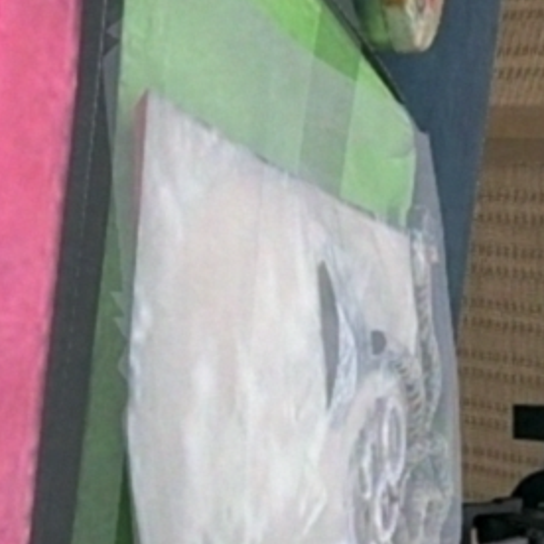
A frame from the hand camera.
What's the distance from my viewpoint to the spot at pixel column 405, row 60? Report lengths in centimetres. 41.9
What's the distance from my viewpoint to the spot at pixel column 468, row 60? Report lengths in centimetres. 57.2
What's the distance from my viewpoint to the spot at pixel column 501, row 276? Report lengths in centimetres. 92.7
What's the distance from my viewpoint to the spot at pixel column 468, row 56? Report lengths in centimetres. 57.0
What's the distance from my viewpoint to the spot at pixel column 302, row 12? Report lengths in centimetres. 27.9
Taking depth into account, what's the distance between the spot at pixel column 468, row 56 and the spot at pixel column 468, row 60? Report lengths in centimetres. 0.3
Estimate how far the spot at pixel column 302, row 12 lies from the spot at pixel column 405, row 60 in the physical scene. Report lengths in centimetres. 15.4
